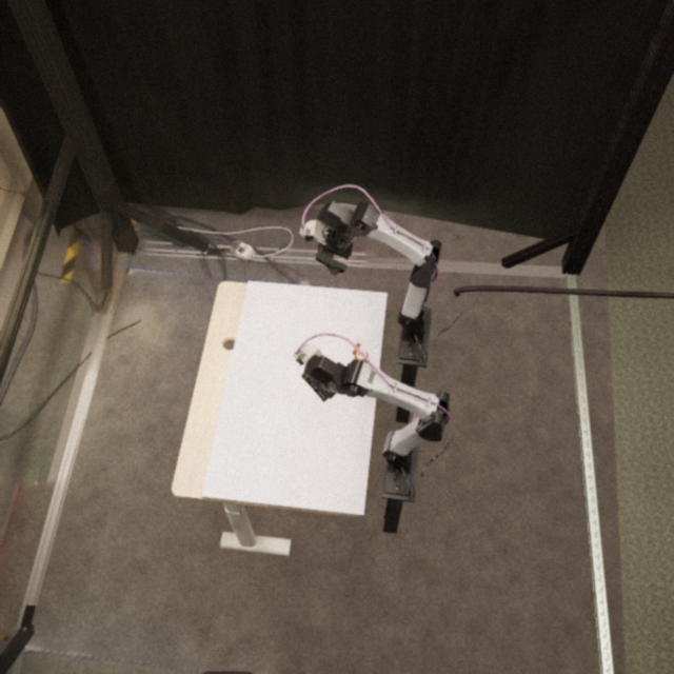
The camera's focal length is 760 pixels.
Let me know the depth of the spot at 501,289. roughly 1.83 m
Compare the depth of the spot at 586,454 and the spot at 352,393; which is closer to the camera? the spot at 352,393
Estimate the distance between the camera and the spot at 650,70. roughly 2.46 m
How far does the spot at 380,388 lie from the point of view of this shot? roughly 1.90 m
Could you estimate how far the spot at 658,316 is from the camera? roughly 3.39 m
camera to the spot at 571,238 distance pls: roughly 3.27 m
